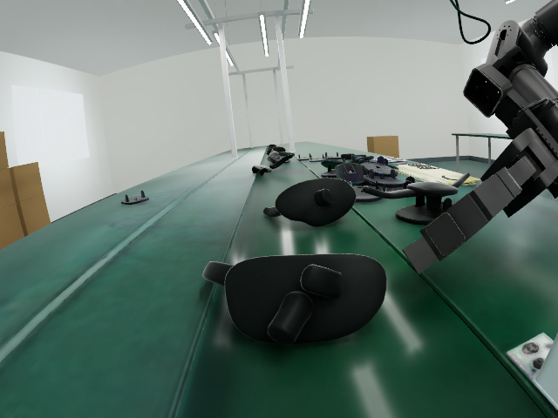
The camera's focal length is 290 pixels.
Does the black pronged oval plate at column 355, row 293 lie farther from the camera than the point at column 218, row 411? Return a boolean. true
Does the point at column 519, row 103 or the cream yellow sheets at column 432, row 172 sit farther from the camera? the cream yellow sheets at column 432, row 172
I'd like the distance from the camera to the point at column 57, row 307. 24.9 cm
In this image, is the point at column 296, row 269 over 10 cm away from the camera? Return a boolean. true
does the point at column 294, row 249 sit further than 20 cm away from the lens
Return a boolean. true
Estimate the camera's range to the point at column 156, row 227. 53.5 cm
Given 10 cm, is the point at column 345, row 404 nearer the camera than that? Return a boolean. false
